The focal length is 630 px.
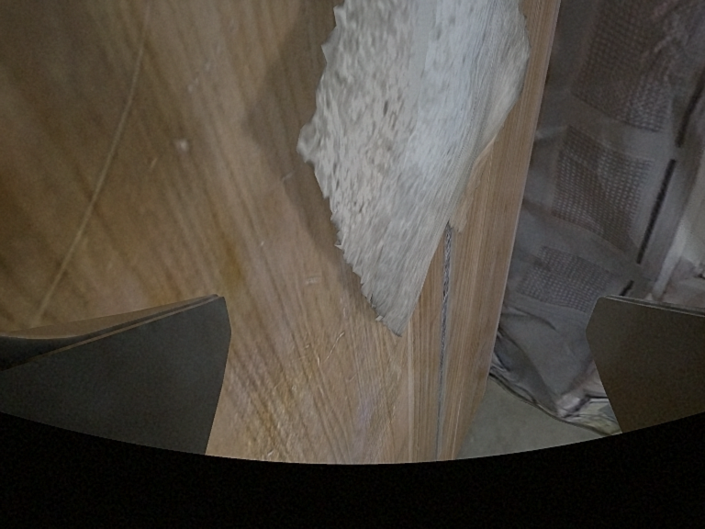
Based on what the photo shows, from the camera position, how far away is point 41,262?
6.00 inches

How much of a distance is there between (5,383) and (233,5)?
0.16 meters

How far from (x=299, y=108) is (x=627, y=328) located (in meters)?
0.16

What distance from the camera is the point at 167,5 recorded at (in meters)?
0.16

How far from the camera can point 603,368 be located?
0.412 feet

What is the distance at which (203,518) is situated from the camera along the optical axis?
0.02 metres

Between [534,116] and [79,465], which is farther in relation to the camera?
[534,116]

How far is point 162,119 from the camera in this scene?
17.3cm

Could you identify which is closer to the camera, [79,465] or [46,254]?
[79,465]

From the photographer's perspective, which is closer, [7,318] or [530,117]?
[7,318]

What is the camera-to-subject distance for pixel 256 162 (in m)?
0.22

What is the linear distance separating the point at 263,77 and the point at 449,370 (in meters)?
0.59

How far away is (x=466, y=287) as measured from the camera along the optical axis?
0.67 m

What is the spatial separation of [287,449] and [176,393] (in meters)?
0.27

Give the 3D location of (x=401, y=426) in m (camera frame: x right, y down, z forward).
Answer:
(0.047, 0.156, 0.611)

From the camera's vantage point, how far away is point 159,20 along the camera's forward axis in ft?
0.53

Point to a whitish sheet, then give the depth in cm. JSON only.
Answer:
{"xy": [377, 108], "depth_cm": 25.2}

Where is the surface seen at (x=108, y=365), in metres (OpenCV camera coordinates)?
(-0.028, 0.011, 0.072)
